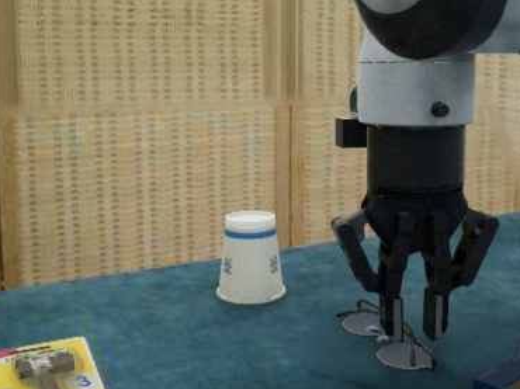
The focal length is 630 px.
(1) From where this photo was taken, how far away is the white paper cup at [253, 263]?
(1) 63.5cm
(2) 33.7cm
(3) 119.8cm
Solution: (1)
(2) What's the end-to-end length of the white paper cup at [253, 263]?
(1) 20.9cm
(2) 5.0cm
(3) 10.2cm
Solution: (3)
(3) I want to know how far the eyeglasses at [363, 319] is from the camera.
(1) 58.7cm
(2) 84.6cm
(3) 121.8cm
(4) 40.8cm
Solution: (1)
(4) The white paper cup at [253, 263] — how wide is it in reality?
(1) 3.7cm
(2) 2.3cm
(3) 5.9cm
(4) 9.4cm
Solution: (3)
